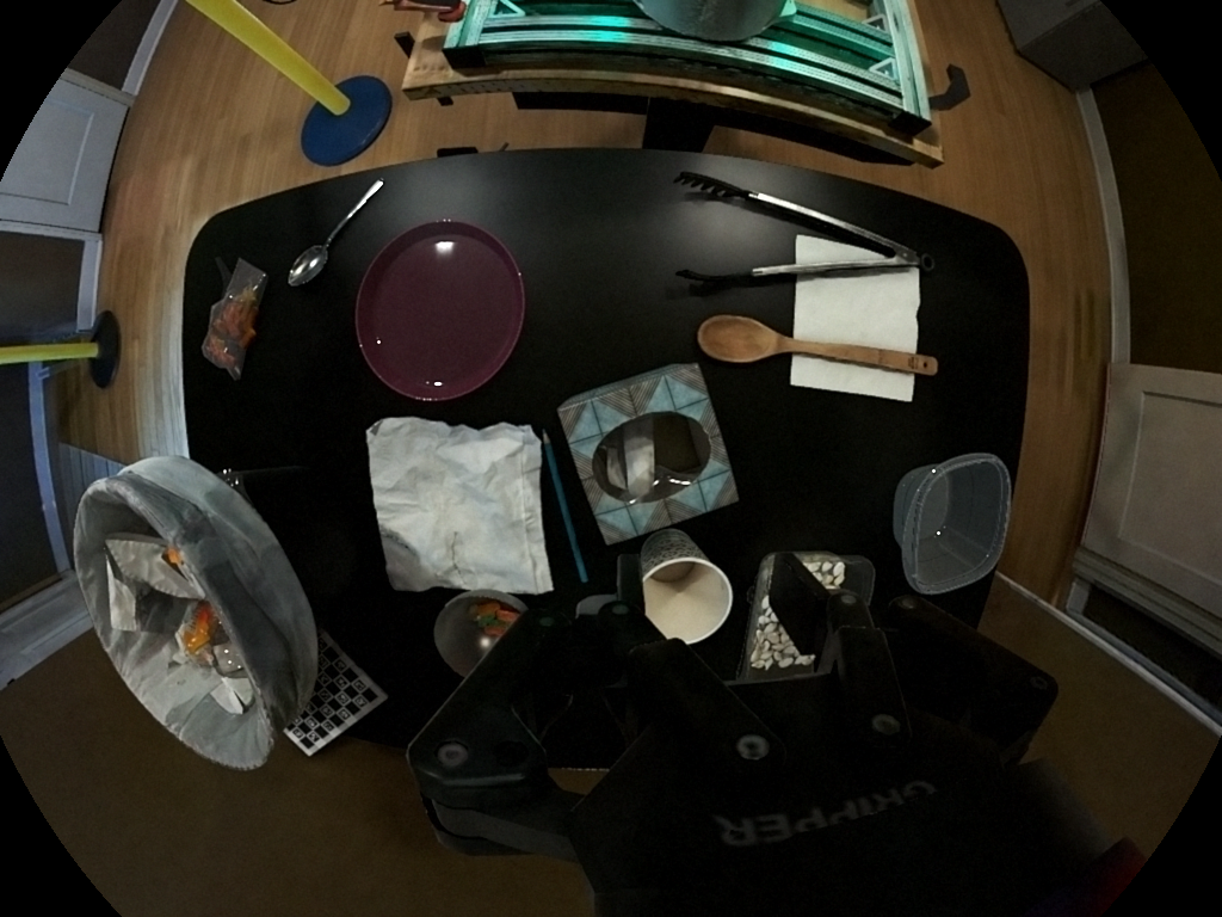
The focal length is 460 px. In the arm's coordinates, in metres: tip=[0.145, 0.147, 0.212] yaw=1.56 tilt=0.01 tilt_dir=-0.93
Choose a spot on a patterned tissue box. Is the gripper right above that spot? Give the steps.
Patterned tissue box: pixel (683, 439)
Spot straight below the gripper: (649, 453)
Error right in the image ≈ 0.041 m
Error up in the image ≈ -0.001 m
Image right, in the arm's axes = (cos(yaw), sin(yaw)) = (cos(1.56), sin(1.56)) = (0.011, 1.000)
Image up, in the arm's axes = (-sin(yaw), cos(yaw)) = (-1.000, 0.011)
Move = error right × image right + error up × image up = 0.041 × (0.011, 1.000) + (-0.001) × (-1.000, 0.011) = (0.001, 0.041) m
Target = tip + move = (0.145, 0.147) + (0.001, 0.041) = (0.146, 0.188) m
Distance to move = √(0.001² + 0.041²) = 0.041 m
Lined up (within 0.02 m)? 0.041 ≥ 0.02, so no
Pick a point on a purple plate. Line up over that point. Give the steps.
Purple plate: pixel (450, 322)
Spot straight below the gripper: (649, 453)
Error right in the image ≈ -0.201 m
Error up in the image ≈ 0.118 m
Image right, in the arm's axes = (cos(yaw), sin(yaw)) = (cos(1.56), sin(1.56)) = (0.011, 1.000)
Image up, in the arm's axes = (-sin(yaw), cos(yaw)) = (-1.000, 0.011)
Move = error right × image right + error up × image up = -0.201 × (0.011, 1.000) + 0.118 × (-1.000, 0.011) = (-0.120, -0.200) m
Target = tip + move = (0.145, 0.147) + (-0.120, -0.200) = (0.025, -0.053) m
Distance to move = √((-0.120)² + (-0.200)²) = 0.233 m
Already lined up (within 0.02 m)? 0.233 ≥ 0.02, so no
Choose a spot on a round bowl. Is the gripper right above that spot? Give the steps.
Round bowl: pixel (458, 633)
Spot straight below the gripper: (649, 453)
Error right in the image ≈ -0.207 m
Error up in the image ≈ -0.230 m
Image right, in the arm's axes = (cos(yaw), sin(yaw)) = (cos(1.56), sin(1.56)) = (0.011, 1.000)
Image up, in the arm's axes = (-sin(yaw), cos(yaw)) = (-1.000, 0.011)
Move = error right × image right + error up × image up = -0.207 × (0.011, 1.000) + (-0.230) × (-1.000, 0.011) = (0.228, -0.210) m
Target = tip + move = (0.145, 0.147) + (0.228, -0.210) = (0.373, -0.063) m
Distance to move = √(0.228² + (-0.210)²) = 0.310 m
Lined up (within 0.02 m)? 0.310 ≥ 0.02, so no
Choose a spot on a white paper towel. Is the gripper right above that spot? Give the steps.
White paper towel: pixel (840, 313)
Spot straight below the gripper: (649, 453)
Error right in the image ≈ 0.214 m
Error up in the image ≈ 0.146 m
Image right, in the arm's axes = (cos(yaw), sin(yaw)) = (cos(1.56), sin(1.56)) = (0.011, 1.000)
Image up, in the arm's axes = (-sin(yaw), cos(yaw)) = (-1.000, 0.011)
Move = error right × image right + error up × image up = 0.214 × (0.011, 1.000) + 0.146 × (-1.000, 0.011) = (-0.144, 0.216) m
Target = tip + move = (0.145, 0.147) + (-0.144, 0.216) = (0.001, 0.363) m
Distance to move = √((-0.144)² + 0.216²) = 0.260 m
Lined up (within 0.02 m)? 0.260 ≥ 0.02, so no
